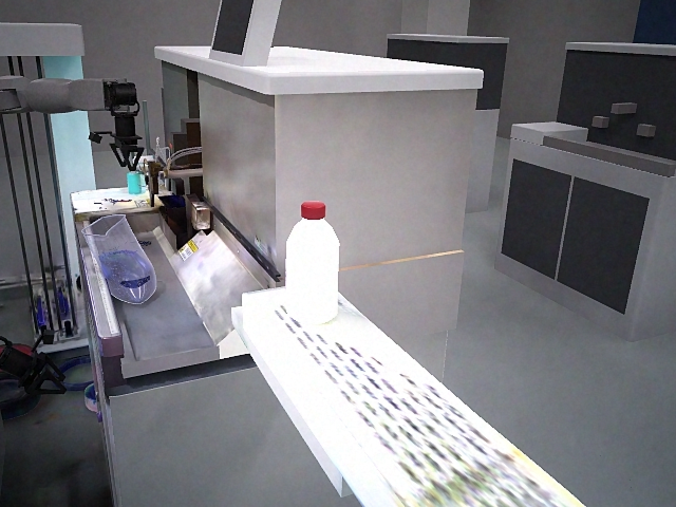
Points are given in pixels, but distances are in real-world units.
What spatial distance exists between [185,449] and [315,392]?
53.1 centimetres

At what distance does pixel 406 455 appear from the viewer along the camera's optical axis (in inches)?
26.57

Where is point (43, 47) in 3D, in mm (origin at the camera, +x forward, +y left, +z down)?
(2230, 1092, -767)

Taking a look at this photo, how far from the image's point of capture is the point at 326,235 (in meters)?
0.919

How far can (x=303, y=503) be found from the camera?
138.2cm

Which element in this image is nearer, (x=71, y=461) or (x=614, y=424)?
(x=71, y=461)

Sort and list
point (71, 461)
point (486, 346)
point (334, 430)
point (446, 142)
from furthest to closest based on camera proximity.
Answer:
point (486, 346) → point (71, 461) → point (446, 142) → point (334, 430)

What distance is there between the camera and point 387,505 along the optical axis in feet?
2.080

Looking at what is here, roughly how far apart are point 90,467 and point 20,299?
150.4cm

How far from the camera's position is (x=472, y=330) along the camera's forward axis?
2.966 m

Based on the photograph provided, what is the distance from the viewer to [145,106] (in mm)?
2647

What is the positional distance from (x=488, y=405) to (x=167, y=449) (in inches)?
60.22

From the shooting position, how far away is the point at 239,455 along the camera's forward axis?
1.258 meters

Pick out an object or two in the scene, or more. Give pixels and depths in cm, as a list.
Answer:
- grey trough (172, 237): 159.6 cm

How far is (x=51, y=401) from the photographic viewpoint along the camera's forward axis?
2306 millimetres

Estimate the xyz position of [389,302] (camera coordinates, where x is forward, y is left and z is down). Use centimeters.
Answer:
(127.8, -10.7, 10.3)

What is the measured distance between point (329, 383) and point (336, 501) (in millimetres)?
743

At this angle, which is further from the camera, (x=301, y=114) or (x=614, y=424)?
(x=614, y=424)
